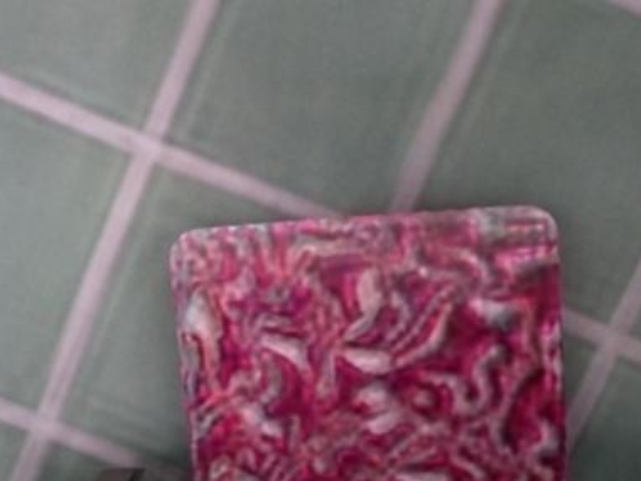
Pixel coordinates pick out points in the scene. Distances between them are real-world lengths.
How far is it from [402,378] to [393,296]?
1.3 centimetres

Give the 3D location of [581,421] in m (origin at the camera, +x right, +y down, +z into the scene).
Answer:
(0.040, 0.028, 0.150)

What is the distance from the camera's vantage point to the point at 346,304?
14.5 cm

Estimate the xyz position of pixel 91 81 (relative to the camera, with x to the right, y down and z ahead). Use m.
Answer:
(-0.033, -0.023, 0.144)

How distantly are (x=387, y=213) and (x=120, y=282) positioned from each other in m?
0.042

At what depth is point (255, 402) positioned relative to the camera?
0.483 feet

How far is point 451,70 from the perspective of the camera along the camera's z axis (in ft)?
0.468

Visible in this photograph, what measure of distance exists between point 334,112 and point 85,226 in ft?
0.135

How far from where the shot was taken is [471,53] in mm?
142

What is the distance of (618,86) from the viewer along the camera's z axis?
0.468 feet

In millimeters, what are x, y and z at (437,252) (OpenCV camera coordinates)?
(17, 2, 142)

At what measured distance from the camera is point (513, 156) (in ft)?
0.474

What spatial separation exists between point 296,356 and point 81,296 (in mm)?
34

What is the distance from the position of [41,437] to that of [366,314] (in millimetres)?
55

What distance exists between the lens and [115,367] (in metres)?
0.151

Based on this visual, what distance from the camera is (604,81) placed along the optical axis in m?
0.143

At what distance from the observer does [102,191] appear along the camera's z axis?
0.479 ft
